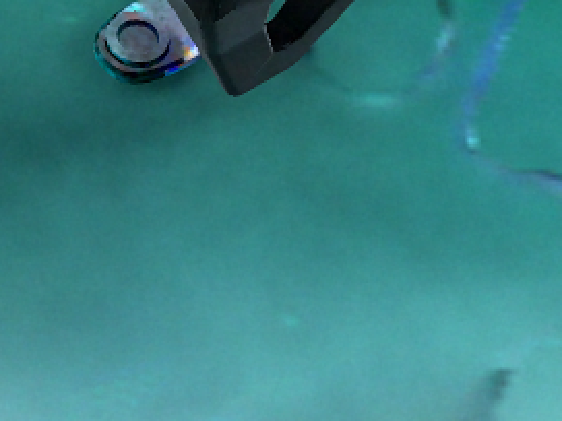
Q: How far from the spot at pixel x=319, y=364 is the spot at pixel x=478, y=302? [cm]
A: I get 3.3 cm.
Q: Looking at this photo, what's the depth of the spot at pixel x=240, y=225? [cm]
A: The depth is 21.5 cm.
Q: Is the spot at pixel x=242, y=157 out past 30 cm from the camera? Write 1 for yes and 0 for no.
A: 0
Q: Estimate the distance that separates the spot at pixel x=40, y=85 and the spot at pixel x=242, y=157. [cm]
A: Roughly 4.1 cm in a straight line.
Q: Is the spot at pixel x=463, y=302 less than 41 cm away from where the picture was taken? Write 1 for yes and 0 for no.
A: 1
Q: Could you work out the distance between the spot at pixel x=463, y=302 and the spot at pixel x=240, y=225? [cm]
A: 4.4 cm or so.
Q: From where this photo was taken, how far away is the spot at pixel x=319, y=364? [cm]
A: It's 20.5 cm away.
